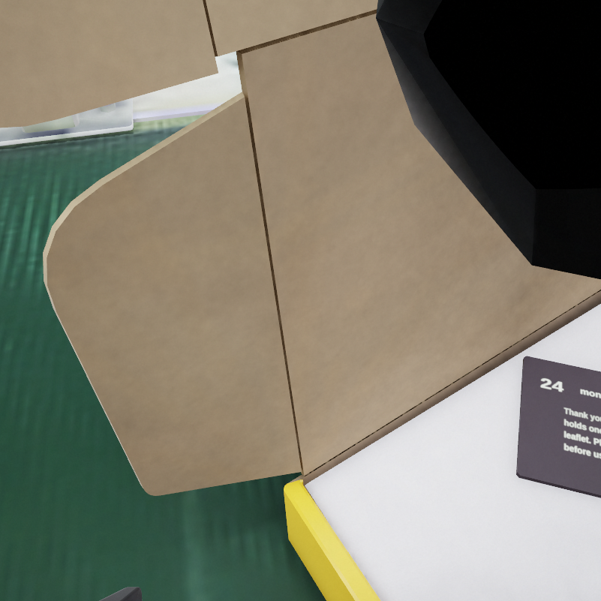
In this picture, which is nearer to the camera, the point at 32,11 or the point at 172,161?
the point at 32,11

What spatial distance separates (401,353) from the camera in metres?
0.201

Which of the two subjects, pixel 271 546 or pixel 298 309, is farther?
pixel 271 546

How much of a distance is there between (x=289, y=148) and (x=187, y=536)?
180mm

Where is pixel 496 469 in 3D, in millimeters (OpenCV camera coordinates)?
(70, 60, 217)

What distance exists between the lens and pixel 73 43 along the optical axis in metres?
0.095

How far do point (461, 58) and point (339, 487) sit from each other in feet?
0.673

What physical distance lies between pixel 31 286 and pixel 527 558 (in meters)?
0.280

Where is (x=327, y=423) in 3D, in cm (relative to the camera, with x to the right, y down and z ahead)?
(0.9, 4.0, 20.0)

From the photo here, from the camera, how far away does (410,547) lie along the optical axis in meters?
0.200

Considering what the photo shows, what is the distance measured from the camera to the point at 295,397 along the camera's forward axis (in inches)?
7.16

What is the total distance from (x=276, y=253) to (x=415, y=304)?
0.062 metres

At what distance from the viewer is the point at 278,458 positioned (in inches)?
7.76

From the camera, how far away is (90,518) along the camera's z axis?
0.256 metres

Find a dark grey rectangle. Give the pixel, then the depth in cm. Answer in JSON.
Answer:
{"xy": [569, 436], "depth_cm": 22.2}

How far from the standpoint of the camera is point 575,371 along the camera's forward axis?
240 mm

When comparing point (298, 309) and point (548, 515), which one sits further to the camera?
point (548, 515)

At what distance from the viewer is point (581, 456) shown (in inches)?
8.53
